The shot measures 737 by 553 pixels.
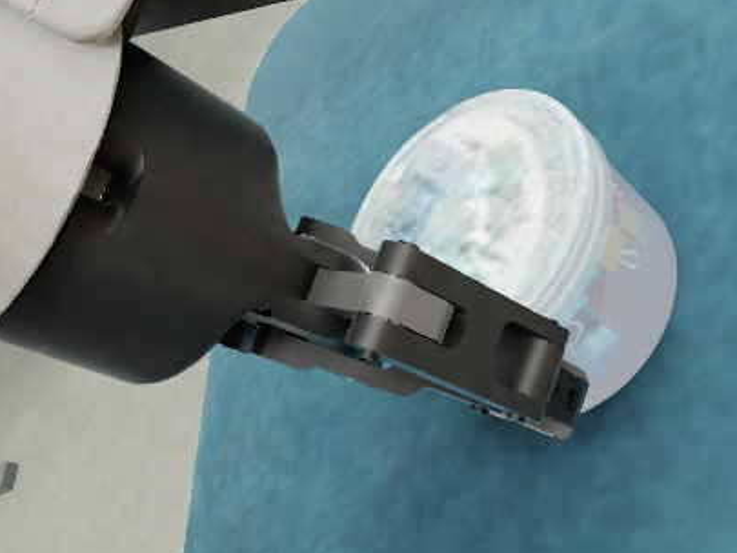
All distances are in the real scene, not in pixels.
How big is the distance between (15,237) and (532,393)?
0.393 feet

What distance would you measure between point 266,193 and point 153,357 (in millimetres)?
45

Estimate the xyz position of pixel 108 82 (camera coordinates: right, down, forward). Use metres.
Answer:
(-0.049, -0.037, 0.170)

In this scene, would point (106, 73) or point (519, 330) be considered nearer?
point (106, 73)

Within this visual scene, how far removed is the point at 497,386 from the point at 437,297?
28 mm

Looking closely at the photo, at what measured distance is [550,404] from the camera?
0.793 feet

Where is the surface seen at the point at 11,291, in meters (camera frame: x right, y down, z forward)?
(-0.067, 0.003, 0.167)

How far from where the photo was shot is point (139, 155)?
0.18m

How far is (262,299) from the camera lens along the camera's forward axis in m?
0.20

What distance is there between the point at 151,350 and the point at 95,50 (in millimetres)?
65

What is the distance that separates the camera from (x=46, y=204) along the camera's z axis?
0.533ft

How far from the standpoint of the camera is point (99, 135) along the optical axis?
16.7 cm

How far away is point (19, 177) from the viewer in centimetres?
15.9

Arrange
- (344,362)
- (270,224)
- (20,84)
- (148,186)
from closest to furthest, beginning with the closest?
(20,84) → (148,186) → (270,224) → (344,362)

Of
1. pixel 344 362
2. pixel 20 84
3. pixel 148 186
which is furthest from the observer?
pixel 344 362

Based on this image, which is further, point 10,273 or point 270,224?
point 270,224

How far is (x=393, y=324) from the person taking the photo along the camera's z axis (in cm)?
18.5

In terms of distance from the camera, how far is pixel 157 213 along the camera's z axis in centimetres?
18.2

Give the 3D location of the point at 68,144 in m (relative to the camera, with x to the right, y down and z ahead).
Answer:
(-0.055, -0.024, 0.163)

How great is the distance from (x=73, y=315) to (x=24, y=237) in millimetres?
26

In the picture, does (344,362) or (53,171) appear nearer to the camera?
(53,171)

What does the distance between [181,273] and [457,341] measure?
6.3 cm

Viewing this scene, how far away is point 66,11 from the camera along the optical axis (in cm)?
16.4
